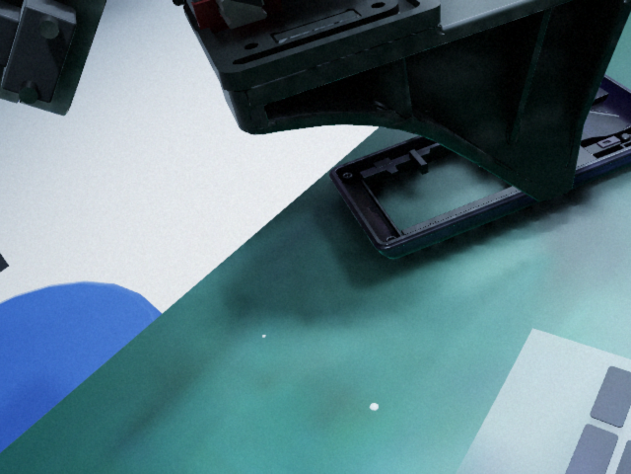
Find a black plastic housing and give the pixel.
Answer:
(420, 149)

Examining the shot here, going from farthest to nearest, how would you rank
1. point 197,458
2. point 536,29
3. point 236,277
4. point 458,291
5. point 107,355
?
point 107,355 > point 236,277 > point 458,291 > point 197,458 > point 536,29

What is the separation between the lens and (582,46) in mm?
179

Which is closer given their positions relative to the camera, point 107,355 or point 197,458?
point 197,458

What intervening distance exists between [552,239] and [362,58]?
117 mm

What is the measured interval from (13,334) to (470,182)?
1.977 feet

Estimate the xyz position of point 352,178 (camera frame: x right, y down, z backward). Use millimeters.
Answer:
(15, -23, -267)

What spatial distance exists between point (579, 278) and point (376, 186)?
0.092 meters

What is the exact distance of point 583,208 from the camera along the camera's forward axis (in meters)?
0.236

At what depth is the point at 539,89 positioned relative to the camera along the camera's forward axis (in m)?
0.186

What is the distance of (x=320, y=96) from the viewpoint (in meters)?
0.158

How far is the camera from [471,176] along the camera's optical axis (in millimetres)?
264

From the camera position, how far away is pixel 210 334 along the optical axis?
230 mm

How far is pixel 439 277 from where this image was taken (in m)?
0.226

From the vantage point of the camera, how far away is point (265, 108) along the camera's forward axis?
149 millimetres

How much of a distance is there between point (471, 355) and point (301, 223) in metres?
0.093

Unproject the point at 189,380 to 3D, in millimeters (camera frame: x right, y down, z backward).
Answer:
(-40, 46, -217)

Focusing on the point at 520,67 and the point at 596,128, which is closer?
the point at 520,67
